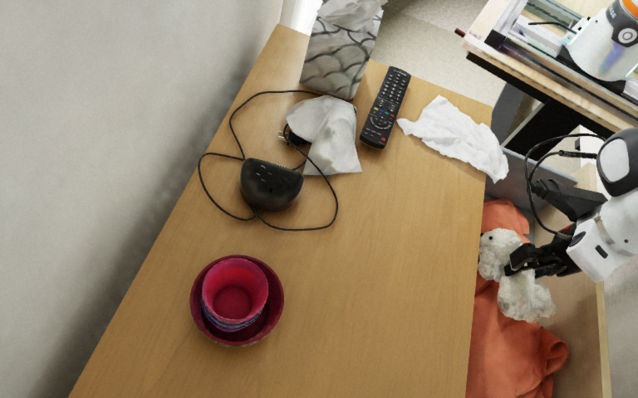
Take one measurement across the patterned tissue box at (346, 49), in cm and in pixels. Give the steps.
Actual size ~ 10.9 cm
Opposite edges: (309, 40), (370, 56)
Size in the image = sqrt((370 - 309)**2 + (56 - 40)**2) = 63 px
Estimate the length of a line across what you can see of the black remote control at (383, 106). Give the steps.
Actual size ~ 4.9 cm
Opposite edges: (373, 102), (397, 113)
Size in the image = sqrt((397 - 373)**2 + (113 - 102)**2) = 26 px
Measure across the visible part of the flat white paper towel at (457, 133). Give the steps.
Actual size ~ 20.1 cm
Opposite edges: (421, 114), (507, 161)
Size in the image = sqrt((507 - 421)**2 + (161 - 114)**2) = 98 px
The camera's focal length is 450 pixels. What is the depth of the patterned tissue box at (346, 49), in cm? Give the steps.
Depth = focal length * actual size / size in the image = 450 * 10.9 / 63 = 77.9 cm
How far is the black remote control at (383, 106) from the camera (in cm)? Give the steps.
Depth = focal length * actual size / size in the image = 450 * 4.9 / 26 = 84.8 cm
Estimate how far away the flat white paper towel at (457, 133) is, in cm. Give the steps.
Depth = focal length * actual size / size in the image = 450 * 20.1 / 98 = 92.3 cm
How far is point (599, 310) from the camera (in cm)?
80.8
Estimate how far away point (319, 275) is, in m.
0.673
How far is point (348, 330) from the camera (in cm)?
64.0
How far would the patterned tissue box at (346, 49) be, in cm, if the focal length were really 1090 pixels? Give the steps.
Depth = focal length * actual size / size in the image = 1090 * 10.9 / 63 = 188.6 cm
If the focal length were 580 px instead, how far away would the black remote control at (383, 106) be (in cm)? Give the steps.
Depth = focal length * actual size / size in the image = 580 * 4.9 / 26 = 109.3 cm
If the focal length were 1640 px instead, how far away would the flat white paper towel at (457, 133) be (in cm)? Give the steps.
Depth = focal length * actual size / size in the image = 1640 * 20.1 / 98 = 336.4 cm
